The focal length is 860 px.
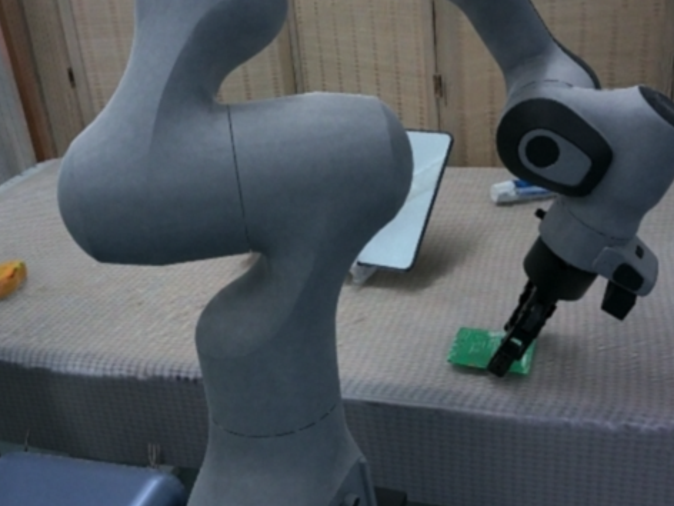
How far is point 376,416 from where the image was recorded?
966mm

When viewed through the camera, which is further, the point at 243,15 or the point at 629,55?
the point at 629,55

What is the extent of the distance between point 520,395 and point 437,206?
55.1 centimetres

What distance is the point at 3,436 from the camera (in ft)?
3.925

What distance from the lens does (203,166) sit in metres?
0.577

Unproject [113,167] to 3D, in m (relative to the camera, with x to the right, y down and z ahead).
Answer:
(-0.149, -0.057, 0.577)

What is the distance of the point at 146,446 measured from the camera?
110.9 cm

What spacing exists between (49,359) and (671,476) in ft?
2.482

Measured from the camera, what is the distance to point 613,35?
1.609 meters

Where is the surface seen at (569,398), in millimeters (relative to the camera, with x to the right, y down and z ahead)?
(248, 155, 906)

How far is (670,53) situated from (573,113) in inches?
39.30

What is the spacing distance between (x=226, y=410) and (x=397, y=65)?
3.613 feet

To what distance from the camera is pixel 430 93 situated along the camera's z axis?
1.580 metres

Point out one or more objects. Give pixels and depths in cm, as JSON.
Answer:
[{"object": "orange tape measure", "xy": [10, 275], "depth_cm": 127.6}]

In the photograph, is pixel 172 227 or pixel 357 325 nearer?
pixel 172 227

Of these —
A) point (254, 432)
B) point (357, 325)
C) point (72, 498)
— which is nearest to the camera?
point (254, 432)

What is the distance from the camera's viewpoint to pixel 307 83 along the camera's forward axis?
193.1 centimetres

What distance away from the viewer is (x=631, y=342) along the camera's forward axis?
0.990 m
